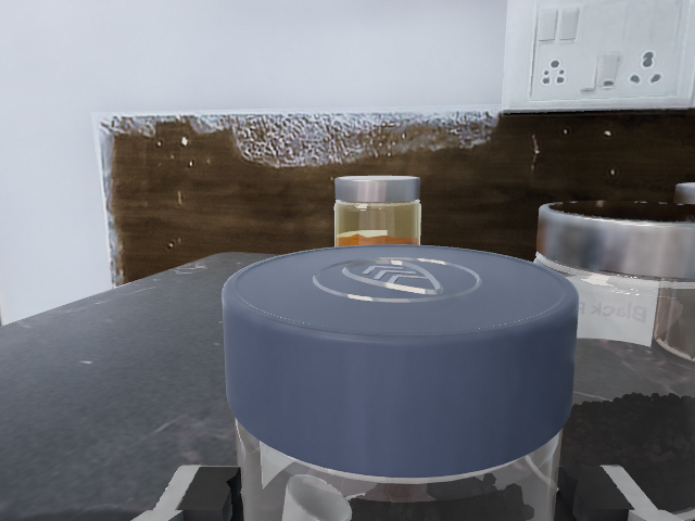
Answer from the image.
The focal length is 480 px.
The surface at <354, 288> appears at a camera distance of 5 inches.
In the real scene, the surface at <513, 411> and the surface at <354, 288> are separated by 2 inches, point to point.
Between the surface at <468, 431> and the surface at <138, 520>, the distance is 3 inches.
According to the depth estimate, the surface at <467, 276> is 5 inches from the camera.
